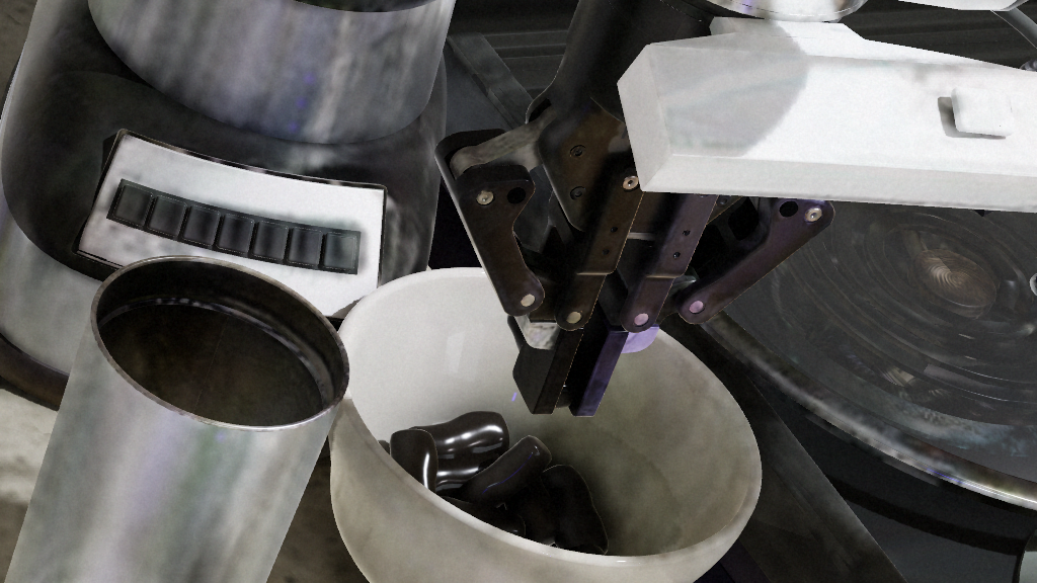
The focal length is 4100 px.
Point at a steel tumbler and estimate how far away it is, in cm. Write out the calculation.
Position in the image: (234, 372)
Endpoints: (60, 404), (307, 481)
Size in pixels = √((307 - 60)² + (481 - 404)²) = 259 px
Actual size ≈ 7.7 cm
Distance = focal length × actual size / size in pixels = 4100 × 7.7 / 259 = 121.9 cm
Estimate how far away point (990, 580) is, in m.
1.49
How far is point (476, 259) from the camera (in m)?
1.63
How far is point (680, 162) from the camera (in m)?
1.13
